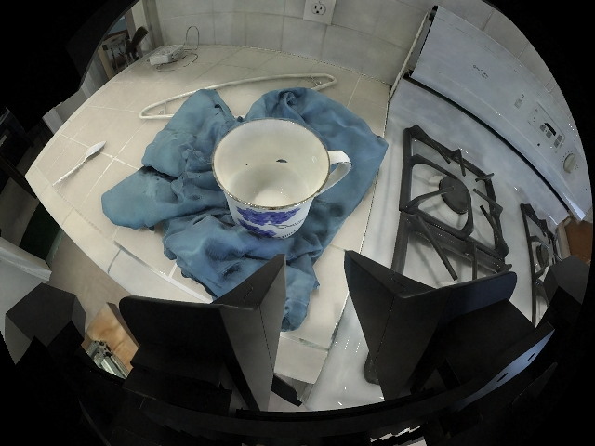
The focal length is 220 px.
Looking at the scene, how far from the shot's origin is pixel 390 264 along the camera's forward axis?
0.255 metres

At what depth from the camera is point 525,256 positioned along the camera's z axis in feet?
0.971

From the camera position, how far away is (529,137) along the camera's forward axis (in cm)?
24.9

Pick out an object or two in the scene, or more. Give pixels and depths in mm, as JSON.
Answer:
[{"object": "stove grate", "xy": [409, 224], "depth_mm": 276}, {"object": "white mug", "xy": [290, 190], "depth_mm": 251}]

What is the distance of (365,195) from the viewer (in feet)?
0.928

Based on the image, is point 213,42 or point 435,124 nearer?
point 435,124

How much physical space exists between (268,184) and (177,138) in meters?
0.136

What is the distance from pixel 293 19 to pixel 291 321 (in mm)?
613

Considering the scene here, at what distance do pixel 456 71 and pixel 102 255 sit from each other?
631 mm

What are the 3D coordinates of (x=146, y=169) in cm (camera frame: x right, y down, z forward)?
(-20.7, -7.3, 24.3)

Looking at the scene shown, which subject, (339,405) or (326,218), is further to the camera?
(326,218)

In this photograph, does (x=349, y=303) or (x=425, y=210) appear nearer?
(x=349, y=303)

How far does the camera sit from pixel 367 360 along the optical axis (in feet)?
0.642

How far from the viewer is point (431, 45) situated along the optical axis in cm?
23.9

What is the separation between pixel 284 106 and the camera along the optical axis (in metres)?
0.302

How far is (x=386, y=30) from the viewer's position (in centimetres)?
32.2

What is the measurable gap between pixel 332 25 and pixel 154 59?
46.7 centimetres

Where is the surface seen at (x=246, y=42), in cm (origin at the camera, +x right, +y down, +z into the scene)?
(-14.2, -50.7, 45.2)
